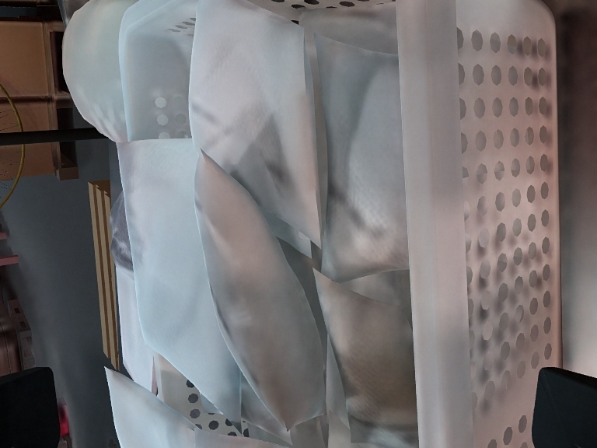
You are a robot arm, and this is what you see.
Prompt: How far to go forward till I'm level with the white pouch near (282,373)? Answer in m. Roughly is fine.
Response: About 0.14 meters

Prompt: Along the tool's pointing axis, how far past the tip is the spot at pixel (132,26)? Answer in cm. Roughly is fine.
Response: About 32 centimeters

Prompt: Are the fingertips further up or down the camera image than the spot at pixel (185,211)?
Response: Down

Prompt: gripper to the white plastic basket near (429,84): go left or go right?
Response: Right

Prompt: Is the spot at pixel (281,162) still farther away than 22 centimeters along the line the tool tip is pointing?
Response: No

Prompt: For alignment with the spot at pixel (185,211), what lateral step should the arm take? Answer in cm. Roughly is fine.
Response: Left 6 centimeters

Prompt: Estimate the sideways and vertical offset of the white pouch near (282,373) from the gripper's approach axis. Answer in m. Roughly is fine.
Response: Left 0.01 meters; down 0.08 meters

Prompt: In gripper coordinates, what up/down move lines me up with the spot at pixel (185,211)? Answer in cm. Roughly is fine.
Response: Down 3 centimeters

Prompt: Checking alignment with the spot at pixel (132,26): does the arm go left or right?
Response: Left

